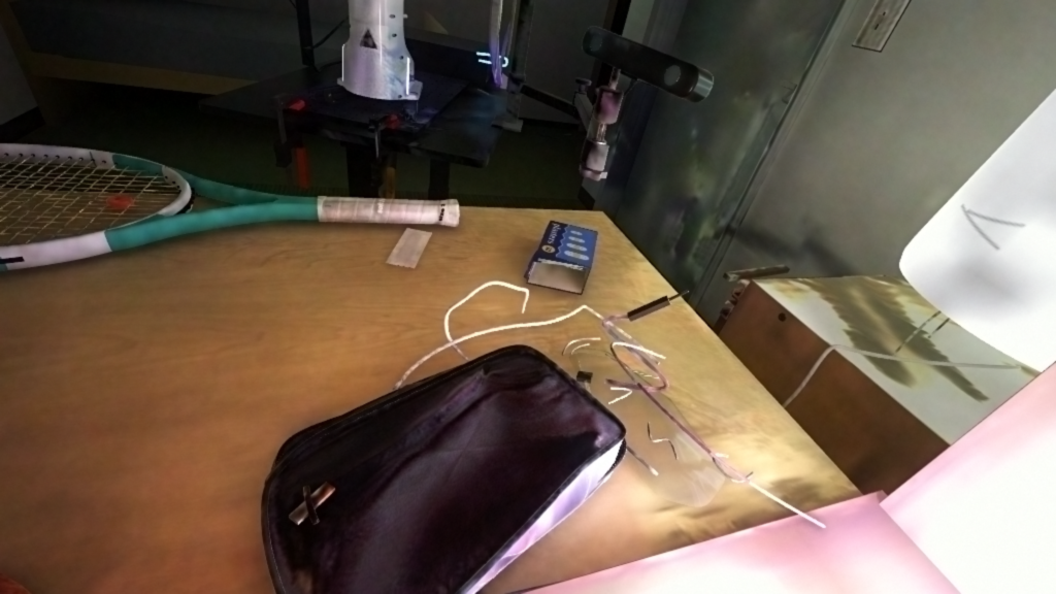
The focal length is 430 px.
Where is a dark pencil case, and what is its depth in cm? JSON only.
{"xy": [454, 456], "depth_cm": 28.8}
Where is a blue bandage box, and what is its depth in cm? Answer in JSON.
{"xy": [571, 269], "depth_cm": 59.9}
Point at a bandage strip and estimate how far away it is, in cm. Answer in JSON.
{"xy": [414, 246], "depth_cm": 57.2}
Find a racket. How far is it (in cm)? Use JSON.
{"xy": [57, 253], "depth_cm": 42.0}
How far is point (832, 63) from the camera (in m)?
1.280
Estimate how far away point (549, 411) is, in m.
0.331
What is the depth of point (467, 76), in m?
1.458
